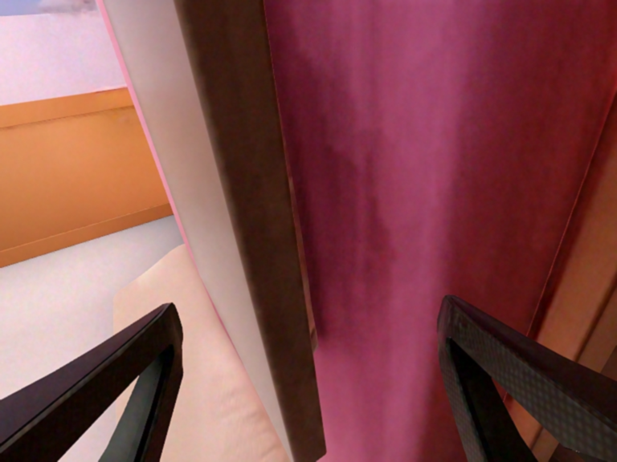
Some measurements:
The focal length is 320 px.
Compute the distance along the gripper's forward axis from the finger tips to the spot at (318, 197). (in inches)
2.9 in
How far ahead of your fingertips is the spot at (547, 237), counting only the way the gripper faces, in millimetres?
101 mm
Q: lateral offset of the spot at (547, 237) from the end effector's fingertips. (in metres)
right by 0.157 m
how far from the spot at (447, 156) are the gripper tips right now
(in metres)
0.095 m
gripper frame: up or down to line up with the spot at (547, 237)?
down
